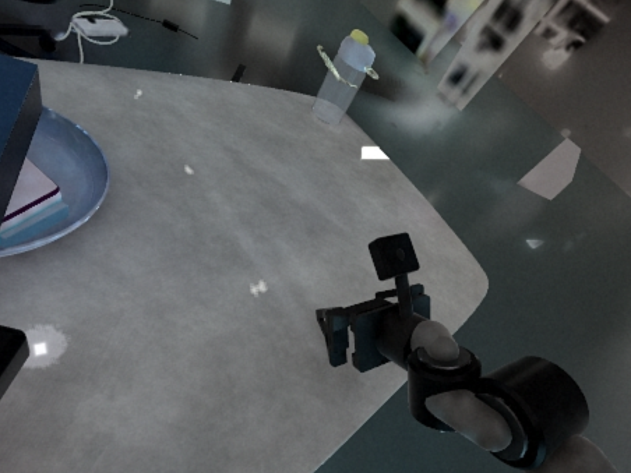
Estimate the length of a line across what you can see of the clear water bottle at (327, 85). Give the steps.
Real size ≈ 13.2 cm
Opposite edges: (313, 112), (342, 60)
Apparent size = √((342 − 313)² + (112 − 60)²) = 60 px
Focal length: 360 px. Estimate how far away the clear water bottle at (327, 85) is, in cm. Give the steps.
Distance = focal length × real size ÷ apparent size = 360 × 13.2 ÷ 60 = 79.2 cm
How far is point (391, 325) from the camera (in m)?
0.36
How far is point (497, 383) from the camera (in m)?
0.25
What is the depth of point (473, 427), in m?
0.24
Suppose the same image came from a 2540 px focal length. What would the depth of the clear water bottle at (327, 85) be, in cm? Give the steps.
Distance = focal length × real size ÷ apparent size = 2540 × 13.2 ÷ 60 = 558.8 cm
